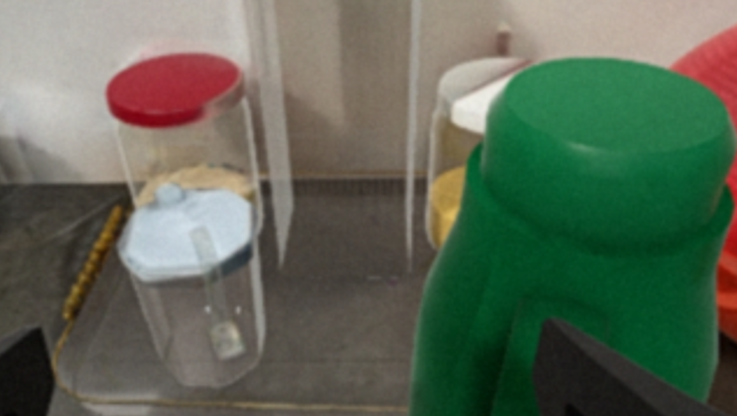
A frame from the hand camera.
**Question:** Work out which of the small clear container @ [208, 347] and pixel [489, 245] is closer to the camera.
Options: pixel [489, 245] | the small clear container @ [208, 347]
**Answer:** pixel [489, 245]

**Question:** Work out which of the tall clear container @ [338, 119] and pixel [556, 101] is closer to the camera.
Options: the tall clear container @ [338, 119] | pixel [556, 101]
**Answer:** pixel [556, 101]

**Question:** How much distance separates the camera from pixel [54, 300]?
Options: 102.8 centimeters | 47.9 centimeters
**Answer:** 47.9 centimeters

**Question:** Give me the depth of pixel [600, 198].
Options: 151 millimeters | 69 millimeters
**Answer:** 151 millimeters

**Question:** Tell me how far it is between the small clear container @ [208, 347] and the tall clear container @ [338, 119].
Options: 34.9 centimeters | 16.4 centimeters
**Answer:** 16.4 centimeters

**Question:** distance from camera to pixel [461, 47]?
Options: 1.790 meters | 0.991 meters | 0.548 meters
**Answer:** 0.548 meters

